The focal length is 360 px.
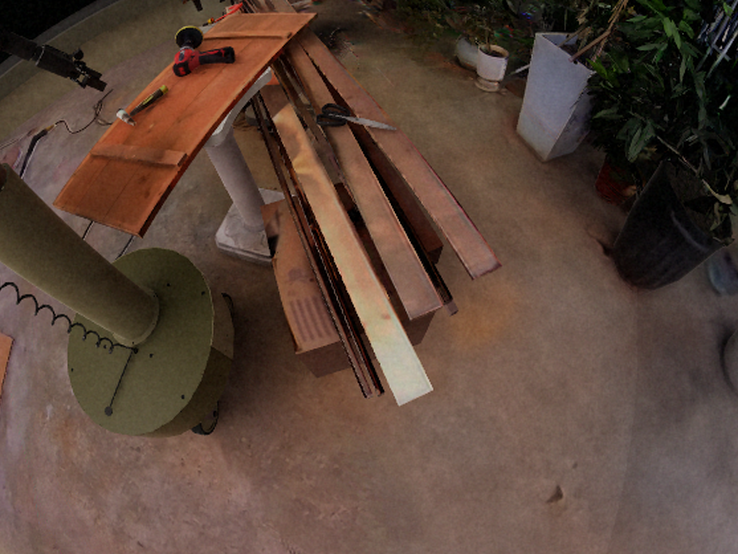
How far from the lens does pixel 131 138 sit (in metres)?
0.724

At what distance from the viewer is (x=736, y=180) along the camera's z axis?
58.6 cm

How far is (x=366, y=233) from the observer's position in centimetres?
85.0

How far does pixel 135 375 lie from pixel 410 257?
82.3cm

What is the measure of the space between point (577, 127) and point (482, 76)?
2.231 ft

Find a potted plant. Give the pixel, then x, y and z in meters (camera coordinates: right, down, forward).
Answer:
(542, 111), at (0.829, -0.784, 1.455)

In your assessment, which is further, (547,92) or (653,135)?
(547,92)

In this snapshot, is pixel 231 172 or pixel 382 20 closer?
pixel 231 172

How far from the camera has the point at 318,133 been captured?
925 mm

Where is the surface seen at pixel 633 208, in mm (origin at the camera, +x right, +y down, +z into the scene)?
(1119, -283, 1214)

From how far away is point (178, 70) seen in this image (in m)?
0.803

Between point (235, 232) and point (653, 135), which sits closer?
point (653, 135)

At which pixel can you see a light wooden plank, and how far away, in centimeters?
(383, 330), 67.0 centimeters

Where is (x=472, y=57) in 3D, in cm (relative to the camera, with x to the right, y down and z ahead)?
(64.5, -136.5, 189.1)

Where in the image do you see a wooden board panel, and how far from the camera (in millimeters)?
[122, 176], 665 millimeters

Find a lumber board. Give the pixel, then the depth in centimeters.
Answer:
(387, 247), 60.3 centimeters

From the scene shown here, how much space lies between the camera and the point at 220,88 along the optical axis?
2.586 ft

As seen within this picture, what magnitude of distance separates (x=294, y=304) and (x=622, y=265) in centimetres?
138.2

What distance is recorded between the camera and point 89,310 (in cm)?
67.6

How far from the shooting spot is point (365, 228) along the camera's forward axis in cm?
85.6

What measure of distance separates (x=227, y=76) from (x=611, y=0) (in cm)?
151.7

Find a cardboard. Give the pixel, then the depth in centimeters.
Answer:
(1, 351), 117.3 centimeters

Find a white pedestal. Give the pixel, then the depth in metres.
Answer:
[237,229], 1.376 metres
